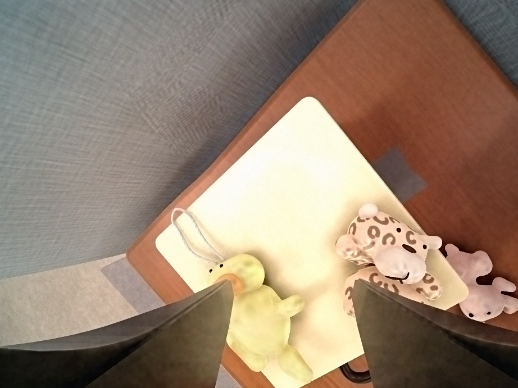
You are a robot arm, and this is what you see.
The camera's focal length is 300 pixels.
Q1. Q: how far are the fingertips from the spot at pixel (184,79)?
A1. 8.2 inches

Q2. Distance between end-effector fingertips and the yellow plush toy at pixel (266,310)?
A2. 2.4 inches

Q3. how far ahead of the gripper tips is the spot at pixel (478,167) along its axis
A3. 5.3 inches

Q4. Sideways move to line up with the spot at pixel (46,250), please.
A4. Left by 9.9 inches

Q5. In the direction the gripper is pointing, how far off is the spot at pixel (46,250)?
A5. 5.4 inches

Q6. left or right for the spot at pixel (478,167)
A6. Right

